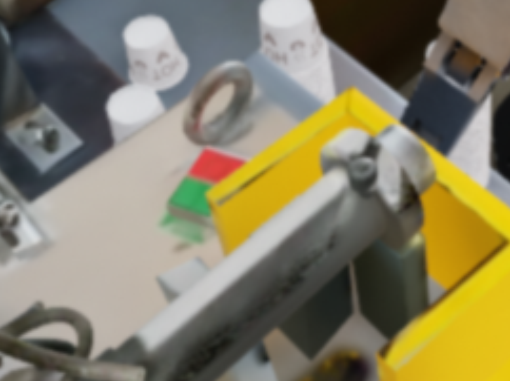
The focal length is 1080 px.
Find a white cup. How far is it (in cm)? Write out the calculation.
Position in the image: (150, 36)
Opposite edges: (151, 16), (161, 90)
Size in pixels = sqrt((161 - 151)**2 + (90 - 16)**2) = 75 px
Actual size ~ 5.8 cm
Depth = focal length * actual size / size in pixels = 1080 * 5.8 / 75 = 83.5 cm
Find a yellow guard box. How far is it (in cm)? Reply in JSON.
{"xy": [489, 373], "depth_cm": 48.0}
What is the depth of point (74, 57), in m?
0.873
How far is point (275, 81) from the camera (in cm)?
60.5
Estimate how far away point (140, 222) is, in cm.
55.2
